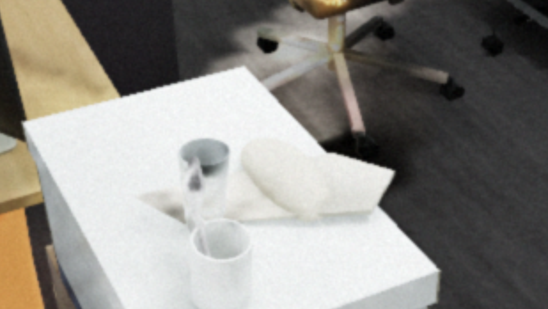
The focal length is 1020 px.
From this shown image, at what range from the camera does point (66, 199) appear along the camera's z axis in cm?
125.7

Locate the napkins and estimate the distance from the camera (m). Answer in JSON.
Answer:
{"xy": [302, 192], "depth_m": 1.224}

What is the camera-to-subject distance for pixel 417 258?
3.850 feet

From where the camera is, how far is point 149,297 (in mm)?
1118

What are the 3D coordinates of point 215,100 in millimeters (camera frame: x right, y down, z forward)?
(-83, -76, 1443)

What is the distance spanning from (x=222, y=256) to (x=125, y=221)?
0.155 m

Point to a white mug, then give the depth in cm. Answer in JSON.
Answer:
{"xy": [213, 279], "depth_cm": 106.5}

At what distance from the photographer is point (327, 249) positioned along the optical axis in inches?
46.64

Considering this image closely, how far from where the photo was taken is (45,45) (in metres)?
1.989

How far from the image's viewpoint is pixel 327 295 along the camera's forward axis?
44.21 inches

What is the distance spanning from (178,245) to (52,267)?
1.639 feet

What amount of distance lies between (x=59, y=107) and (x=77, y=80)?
3.42 inches

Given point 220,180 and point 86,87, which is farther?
point 86,87

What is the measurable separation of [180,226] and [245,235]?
14.5 cm

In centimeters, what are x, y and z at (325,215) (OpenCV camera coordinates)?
(6.0, 7.2, 121.9)

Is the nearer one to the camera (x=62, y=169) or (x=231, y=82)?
(x=62, y=169)

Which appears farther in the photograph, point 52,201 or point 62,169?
point 52,201

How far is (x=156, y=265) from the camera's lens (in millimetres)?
1160

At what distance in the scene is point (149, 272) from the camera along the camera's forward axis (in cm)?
115.1
